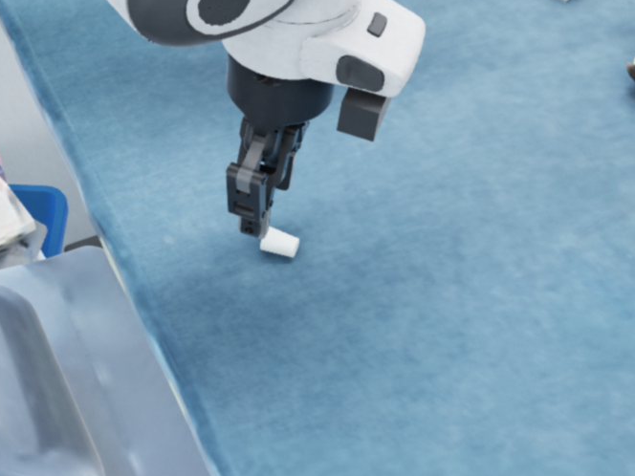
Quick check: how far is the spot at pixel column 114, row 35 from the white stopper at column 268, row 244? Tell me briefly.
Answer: About 31.6 cm.
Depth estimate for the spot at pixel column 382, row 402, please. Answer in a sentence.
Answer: I'd estimate 82.2 cm.
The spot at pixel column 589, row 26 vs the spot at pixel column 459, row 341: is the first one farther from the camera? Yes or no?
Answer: Yes
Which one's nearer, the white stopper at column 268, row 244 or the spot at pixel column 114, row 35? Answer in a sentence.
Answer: The closer one is the white stopper at column 268, row 244.
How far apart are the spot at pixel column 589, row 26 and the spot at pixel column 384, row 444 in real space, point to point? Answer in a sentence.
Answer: My estimate is 52.7 cm.
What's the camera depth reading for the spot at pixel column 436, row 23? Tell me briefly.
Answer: Estimated at 111.8 cm.
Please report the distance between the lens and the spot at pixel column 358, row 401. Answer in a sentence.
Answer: I'd say 82.2 cm.
